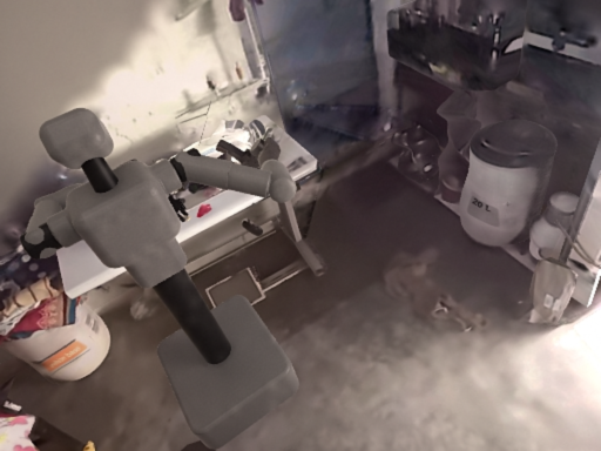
Distance from camera to the spot at (x=221, y=368) minus distance to the spot at (x=62, y=128): what is it?
a. 4.9 ft
b. 2.5 ft
=> b
Distance from camera to the white canister at (x=501, y=192) minus distance to the spot at (x=127, y=256): what is it?
a. 1.2 ft
b. 0.6 ft
c. 0.3 ft
d. 2.4 ft
=> d
Distance from camera to the spot at (x=26, y=342) minus distance to the spot at (x=113, y=174): what is it?
a. 4.4 ft
b. 2.4 ft
=> b
Distance from camera to the spot at (x=100, y=329) minus distance to the spot at (x=126, y=260): what is it?
a. 6.5 ft
b. 3.3 ft
=> b
how far is it the spot at (x=26, y=342) to the white canister at (x=501, y=192)
a. 71.3 ft
b. 15.9 ft
c. 7.5 ft
d. 33.7 ft
=> c
